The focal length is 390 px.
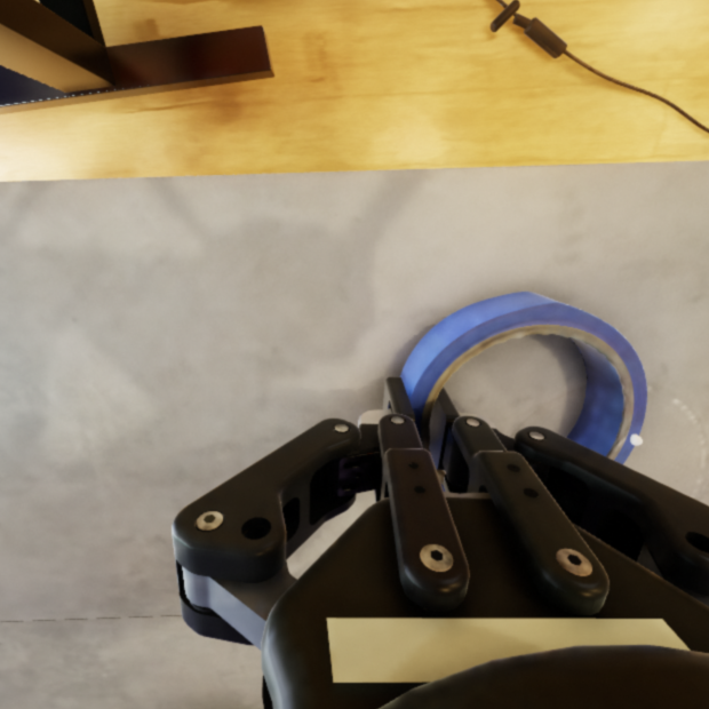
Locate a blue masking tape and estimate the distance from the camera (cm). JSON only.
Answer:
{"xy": [494, 321], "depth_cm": 13.7}

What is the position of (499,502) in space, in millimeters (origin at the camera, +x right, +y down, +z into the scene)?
(33, 34, 89)

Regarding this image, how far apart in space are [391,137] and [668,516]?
86.8 cm

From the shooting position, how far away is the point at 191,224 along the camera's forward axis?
0.149m

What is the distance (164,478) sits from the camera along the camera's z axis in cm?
18.7

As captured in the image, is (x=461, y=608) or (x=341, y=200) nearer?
(x=461, y=608)

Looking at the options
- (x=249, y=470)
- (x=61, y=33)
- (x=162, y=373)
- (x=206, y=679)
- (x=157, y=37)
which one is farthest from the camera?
(x=157, y=37)

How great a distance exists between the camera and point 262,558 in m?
0.075

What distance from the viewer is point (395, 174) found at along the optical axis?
0.144 metres

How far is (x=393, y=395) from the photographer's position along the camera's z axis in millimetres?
148

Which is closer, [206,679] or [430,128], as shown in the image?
[206,679]

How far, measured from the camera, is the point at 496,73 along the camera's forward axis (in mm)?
772

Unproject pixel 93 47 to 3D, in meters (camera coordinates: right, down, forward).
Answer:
(-0.413, -0.486, 0.617)

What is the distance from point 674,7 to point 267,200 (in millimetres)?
1065

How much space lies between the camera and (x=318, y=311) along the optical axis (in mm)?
161

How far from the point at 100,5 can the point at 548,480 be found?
1.067m

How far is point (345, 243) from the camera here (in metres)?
0.152

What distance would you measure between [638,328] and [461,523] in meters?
0.134
